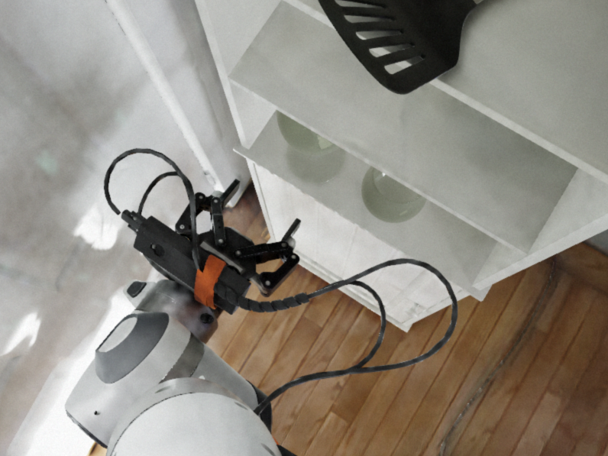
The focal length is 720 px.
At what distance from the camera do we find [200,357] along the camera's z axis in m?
0.69

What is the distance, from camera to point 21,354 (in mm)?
1059

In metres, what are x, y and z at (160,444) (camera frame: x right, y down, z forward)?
(-0.080, 0.119, 0.400)

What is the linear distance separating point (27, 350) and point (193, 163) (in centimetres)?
50.0

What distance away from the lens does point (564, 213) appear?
652mm

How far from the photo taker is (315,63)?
742 mm

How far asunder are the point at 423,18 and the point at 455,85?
0.05m

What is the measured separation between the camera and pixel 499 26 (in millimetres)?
482

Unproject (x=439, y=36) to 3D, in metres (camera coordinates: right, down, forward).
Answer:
(0.089, -0.126, 0.477)

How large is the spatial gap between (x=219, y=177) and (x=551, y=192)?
37.46 inches

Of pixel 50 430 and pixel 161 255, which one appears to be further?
pixel 50 430

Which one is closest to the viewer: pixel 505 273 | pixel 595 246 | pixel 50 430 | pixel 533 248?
pixel 533 248

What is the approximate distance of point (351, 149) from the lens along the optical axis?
0.72 m

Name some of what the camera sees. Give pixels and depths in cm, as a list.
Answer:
- spatula (439, 17): 48.0 cm

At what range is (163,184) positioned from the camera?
1.30 meters

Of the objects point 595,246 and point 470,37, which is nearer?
point 470,37

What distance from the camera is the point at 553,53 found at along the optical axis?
18.80 inches

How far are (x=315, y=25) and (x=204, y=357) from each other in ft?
1.17
